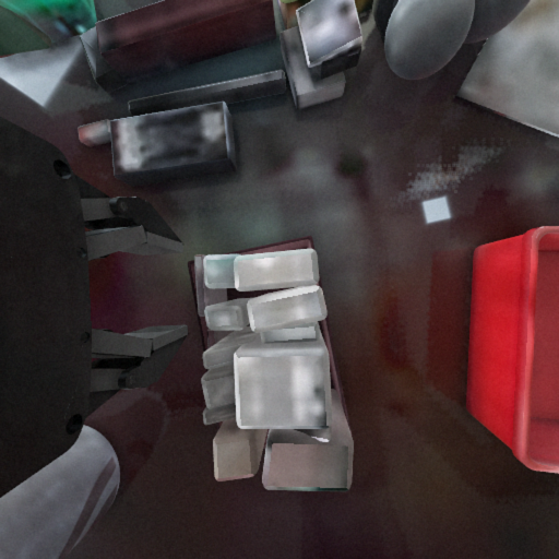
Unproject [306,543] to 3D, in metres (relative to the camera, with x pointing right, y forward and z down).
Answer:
(0.023, 0.208, 0.231)

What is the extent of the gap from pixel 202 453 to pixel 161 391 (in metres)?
0.068

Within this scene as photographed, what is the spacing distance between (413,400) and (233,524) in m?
0.196

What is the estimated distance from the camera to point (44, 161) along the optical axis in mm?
60

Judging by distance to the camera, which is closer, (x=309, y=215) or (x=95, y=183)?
(x=309, y=215)

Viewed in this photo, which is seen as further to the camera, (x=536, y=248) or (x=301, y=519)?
(x=301, y=519)

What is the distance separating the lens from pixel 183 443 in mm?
219

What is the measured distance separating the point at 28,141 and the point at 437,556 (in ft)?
1.162

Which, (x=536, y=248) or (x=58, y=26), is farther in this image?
(x=58, y=26)

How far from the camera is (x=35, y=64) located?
239 mm

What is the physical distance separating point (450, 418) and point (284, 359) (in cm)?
17.3

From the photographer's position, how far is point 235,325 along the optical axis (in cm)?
13.9

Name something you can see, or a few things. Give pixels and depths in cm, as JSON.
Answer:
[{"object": "small rectangular block", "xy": [299, 464], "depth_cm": 13.1}]

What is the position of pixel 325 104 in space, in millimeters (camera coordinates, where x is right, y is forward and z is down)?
(41, 211, -155)

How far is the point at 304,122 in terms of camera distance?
0.697ft

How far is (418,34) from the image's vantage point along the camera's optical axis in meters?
0.156

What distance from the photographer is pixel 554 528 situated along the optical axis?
190 mm

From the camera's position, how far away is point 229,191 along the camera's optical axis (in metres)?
0.218
